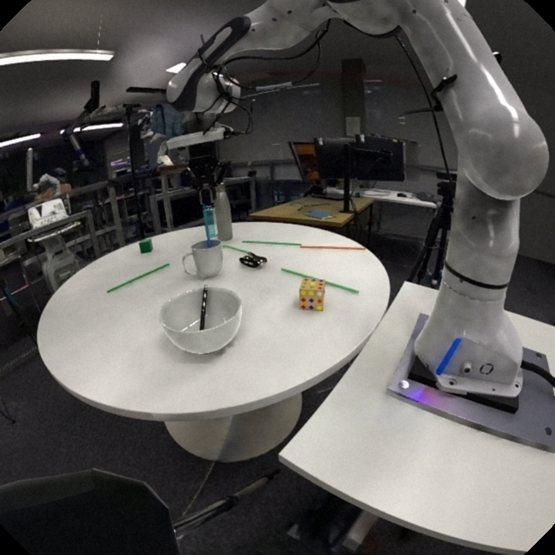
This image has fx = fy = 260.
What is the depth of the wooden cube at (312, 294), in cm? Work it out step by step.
True span ≈ 7.3 cm
Edge pixels: (312, 278), (312, 310)
Span in pixels = 310 − 278 = 32 px
Depth = focal length × true span / span in pixels = 260 × 7.3 / 32 = 59.3 cm
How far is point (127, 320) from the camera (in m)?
0.543
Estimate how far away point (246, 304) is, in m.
0.600
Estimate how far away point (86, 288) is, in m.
0.711
